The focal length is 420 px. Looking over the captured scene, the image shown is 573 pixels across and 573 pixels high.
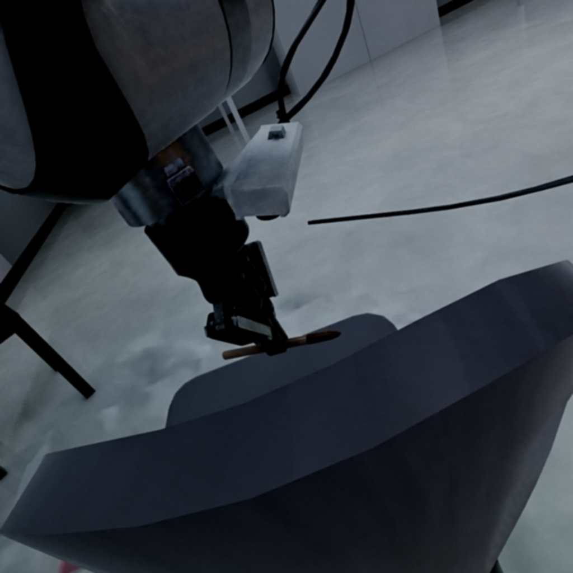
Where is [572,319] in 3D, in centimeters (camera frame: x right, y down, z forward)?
(10.4, 1.2, 15.2)

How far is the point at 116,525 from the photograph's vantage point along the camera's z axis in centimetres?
14.5

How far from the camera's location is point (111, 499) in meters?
0.153

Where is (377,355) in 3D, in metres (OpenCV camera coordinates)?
(0.034, 0.025, 0.153)

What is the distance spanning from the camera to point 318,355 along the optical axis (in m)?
0.683

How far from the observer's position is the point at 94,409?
1.641 m

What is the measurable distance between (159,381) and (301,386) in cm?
157.8

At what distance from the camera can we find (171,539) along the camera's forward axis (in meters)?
0.151

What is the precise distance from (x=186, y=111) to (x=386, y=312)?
128.8cm

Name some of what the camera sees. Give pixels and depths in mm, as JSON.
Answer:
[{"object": "pen", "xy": [319, 338], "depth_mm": 409}, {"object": "black furniture", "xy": [6, 323], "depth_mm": 1473}]

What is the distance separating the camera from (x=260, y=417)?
0.151 meters

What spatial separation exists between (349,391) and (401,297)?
4.433 ft

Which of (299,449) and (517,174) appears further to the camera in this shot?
(517,174)

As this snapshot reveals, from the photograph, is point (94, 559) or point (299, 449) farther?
point (94, 559)

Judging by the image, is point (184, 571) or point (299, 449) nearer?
point (299, 449)

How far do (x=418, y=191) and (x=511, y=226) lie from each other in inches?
21.82

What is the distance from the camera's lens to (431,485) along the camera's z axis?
16.7 cm

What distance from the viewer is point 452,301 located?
133.3 cm
